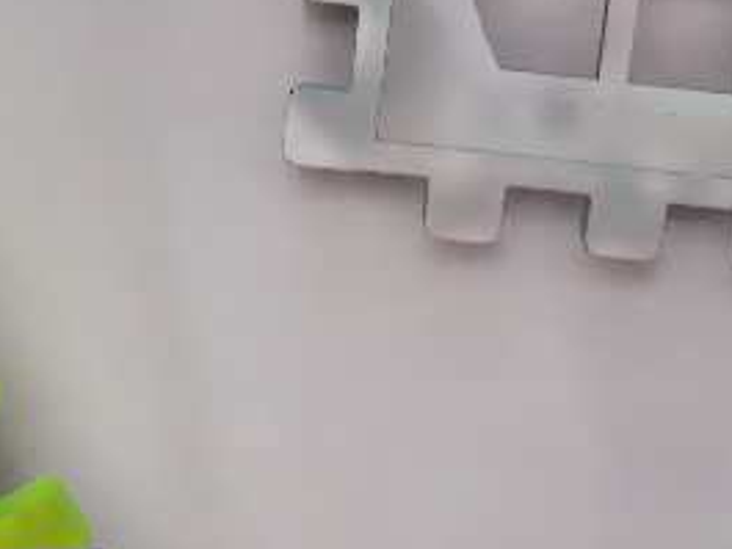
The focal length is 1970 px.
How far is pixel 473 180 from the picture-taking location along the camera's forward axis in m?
0.17

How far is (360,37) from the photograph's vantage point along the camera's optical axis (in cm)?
17.2

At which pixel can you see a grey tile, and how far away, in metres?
(559, 125), 0.175 metres

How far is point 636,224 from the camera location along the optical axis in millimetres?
175

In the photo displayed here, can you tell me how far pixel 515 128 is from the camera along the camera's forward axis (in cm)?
17.5

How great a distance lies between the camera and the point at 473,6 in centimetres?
17.3

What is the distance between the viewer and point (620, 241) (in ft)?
0.57

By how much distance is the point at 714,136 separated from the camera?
6.88 inches

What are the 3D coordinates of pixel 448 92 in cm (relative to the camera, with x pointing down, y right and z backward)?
(-1.6, 0.7, -17.4)

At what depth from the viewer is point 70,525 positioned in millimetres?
160
